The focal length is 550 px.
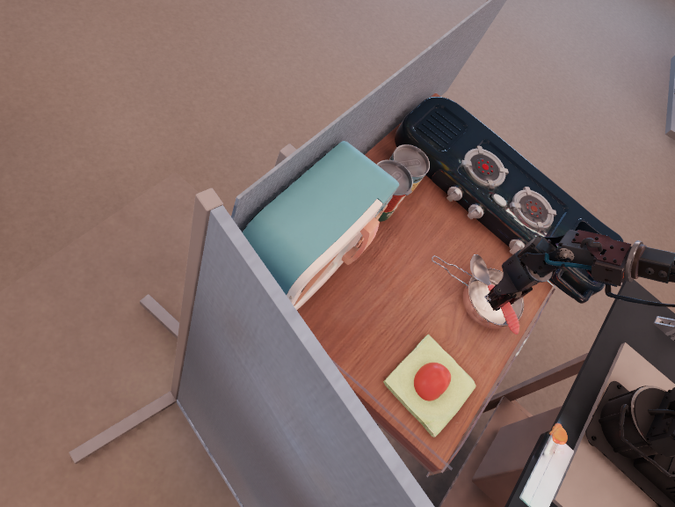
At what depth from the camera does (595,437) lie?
80.4 cm

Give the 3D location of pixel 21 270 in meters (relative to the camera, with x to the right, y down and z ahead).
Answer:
(-0.804, 0.044, 1.389)

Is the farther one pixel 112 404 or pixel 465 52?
pixel 112 404

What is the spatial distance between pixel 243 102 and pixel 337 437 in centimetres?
150.6

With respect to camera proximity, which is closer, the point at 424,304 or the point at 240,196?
the point at 240,196

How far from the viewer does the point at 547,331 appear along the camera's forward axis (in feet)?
5.945

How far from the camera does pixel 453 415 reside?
766mm

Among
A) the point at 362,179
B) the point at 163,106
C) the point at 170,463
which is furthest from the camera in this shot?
the point at 163,106

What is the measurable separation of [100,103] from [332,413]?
148.4cm

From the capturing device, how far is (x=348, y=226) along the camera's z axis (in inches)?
26.97

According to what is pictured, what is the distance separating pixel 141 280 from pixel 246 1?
4.073 ft

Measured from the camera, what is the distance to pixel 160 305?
4.710 ft

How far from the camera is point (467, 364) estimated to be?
82.2cm

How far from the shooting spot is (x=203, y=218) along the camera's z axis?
0.602m

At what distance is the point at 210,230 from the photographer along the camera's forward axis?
0.613 meters

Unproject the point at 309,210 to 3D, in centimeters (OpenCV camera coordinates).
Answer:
(-3.4, -5.3, 67.8)

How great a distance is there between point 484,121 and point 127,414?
66.66 inches
